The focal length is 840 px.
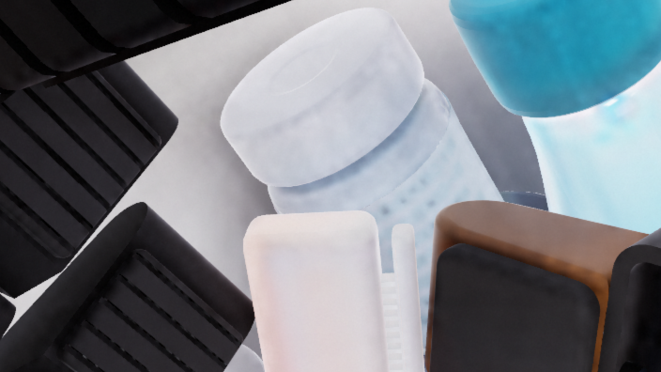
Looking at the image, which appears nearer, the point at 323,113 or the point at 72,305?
the point at 72,305

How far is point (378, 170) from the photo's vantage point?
0.201m

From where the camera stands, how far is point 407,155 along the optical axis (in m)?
0.202

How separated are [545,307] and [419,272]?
11.7 cm

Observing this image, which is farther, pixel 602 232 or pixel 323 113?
pixel 323 113

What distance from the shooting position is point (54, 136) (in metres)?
0.098

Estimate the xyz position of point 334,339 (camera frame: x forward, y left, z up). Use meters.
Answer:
(0.119, -0.001, -0.022)

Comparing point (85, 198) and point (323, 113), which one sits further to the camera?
point (323, 113)

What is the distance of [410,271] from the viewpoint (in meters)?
0.115

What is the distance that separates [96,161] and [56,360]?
0.025 meters

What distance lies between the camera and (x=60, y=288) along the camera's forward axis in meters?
0.115

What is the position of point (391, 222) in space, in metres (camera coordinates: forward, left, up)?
(0.207, -0.015, -0.009)

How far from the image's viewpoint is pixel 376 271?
0.115 metres

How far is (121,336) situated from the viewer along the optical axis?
0.351ft

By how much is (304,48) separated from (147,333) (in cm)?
12.7

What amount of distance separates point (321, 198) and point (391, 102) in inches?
1.15

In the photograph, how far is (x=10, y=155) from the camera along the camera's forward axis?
0.312ft
